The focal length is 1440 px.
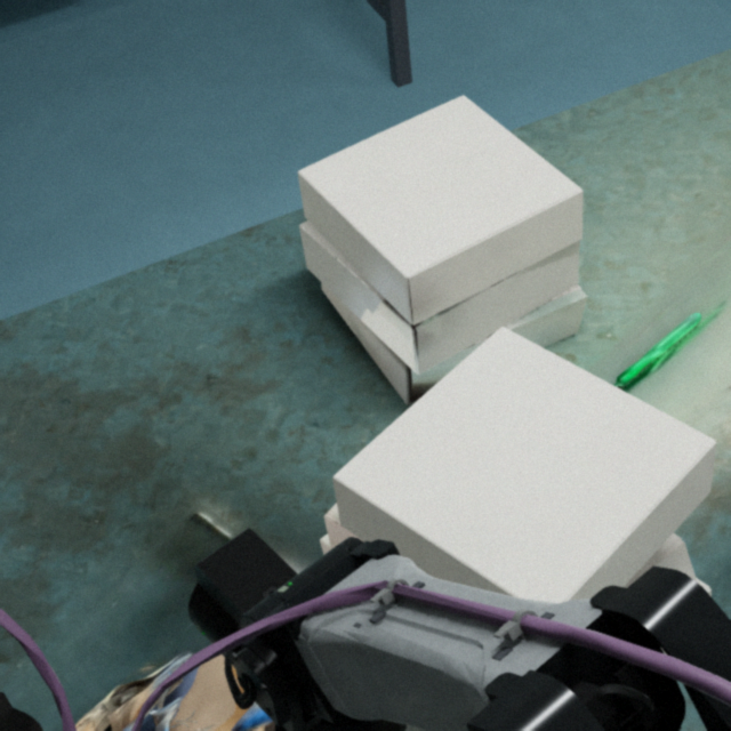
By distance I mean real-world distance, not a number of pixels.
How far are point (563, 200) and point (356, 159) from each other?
176 mm

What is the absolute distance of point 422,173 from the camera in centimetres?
115.1

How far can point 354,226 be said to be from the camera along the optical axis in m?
1.115

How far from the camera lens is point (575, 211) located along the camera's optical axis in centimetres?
112.7

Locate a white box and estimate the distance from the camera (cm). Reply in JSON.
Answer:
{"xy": [481, 221], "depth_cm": 110.3}

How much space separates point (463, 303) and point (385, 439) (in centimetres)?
25.1

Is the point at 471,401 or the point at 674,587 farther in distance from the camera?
the point at 471,401

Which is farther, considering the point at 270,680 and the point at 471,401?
the point at 471,401

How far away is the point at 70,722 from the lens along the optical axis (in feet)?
2.606

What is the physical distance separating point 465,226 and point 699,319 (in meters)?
0.245

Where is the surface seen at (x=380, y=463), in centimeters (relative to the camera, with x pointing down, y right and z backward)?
(6.0, 0.9, -87.9)

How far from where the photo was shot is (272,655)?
0.659 meters

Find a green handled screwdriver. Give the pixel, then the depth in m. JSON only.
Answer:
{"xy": [657, 352], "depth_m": 1.190}

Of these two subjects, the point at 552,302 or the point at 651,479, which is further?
the point at 552,302

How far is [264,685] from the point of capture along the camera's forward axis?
25.77 inches

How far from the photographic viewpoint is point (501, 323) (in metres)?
1.163

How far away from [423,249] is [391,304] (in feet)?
0.185

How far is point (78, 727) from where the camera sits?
38.74 inches

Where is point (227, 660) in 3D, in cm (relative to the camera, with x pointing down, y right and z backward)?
(14.7, -6.9, -71.8)
